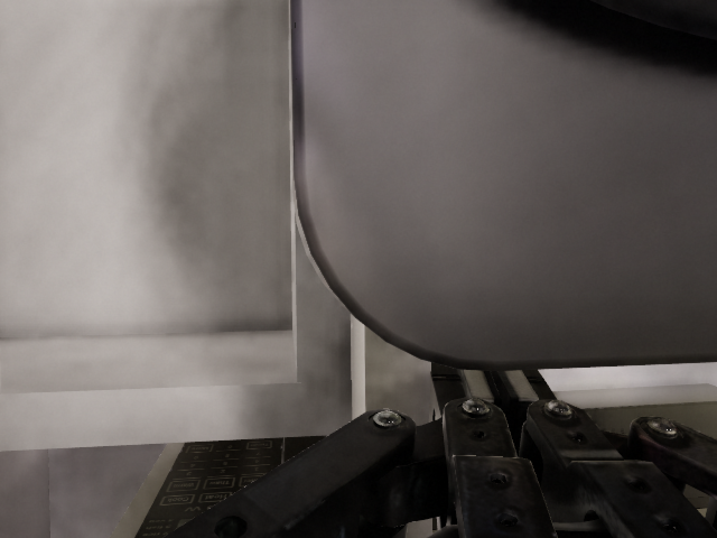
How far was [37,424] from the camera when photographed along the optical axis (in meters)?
0.165

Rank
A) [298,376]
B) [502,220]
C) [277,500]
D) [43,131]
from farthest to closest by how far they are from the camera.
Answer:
1. [43,131]
2. [298,376]
3. [277,500]
4. [502,220]

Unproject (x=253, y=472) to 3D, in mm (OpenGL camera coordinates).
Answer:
(-67, -130, -377)

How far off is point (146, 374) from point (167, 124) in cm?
14.1

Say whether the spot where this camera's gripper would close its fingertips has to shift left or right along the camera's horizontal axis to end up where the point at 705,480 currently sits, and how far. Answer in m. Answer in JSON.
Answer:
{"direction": "right", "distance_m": 0.028}

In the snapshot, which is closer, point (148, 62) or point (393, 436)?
point (393, 436)

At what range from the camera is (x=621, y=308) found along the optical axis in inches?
2.64

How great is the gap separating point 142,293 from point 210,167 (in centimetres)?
6.8

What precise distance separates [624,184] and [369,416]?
0.223ft

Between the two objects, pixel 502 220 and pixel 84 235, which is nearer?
pixel 502 220

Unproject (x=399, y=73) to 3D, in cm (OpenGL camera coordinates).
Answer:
(0.4, 2.1, -6.4)

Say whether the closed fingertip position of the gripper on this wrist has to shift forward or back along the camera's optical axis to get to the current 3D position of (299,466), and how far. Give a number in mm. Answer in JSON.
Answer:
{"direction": "back", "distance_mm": 67}

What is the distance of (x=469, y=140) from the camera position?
0.212 feet

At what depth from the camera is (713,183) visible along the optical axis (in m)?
0.068

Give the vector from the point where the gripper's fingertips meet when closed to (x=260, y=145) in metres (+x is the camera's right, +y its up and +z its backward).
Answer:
(-0.080, 0.089, -0.121)

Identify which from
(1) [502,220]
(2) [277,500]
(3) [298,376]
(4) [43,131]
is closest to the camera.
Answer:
(1) [502,220]

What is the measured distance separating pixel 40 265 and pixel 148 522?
5.68 inches

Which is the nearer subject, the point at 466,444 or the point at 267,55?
the point at 466,444

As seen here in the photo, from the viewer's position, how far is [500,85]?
0.065 metres

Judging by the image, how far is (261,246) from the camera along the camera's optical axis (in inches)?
11.35

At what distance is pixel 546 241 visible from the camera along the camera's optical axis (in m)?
0.066

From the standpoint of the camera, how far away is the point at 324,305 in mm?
174

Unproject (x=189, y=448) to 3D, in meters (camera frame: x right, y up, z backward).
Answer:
(-0.122, -0.130, -0.426)

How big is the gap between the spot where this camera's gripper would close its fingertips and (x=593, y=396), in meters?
0.439

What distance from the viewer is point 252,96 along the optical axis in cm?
28.6

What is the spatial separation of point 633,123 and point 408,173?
0.027m

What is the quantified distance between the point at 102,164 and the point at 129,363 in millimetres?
116
